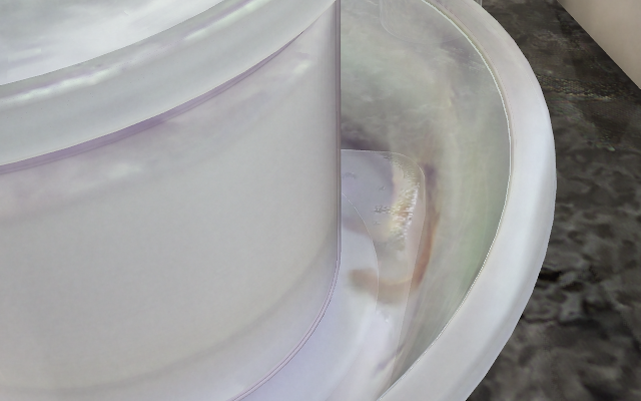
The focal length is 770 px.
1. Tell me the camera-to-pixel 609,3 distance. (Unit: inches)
approximately 13.3 in
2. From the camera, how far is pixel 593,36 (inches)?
approximately 14.4 in
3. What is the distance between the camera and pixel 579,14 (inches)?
approximately 14.7 in
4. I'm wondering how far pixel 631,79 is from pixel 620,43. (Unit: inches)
approximately 0.7 in
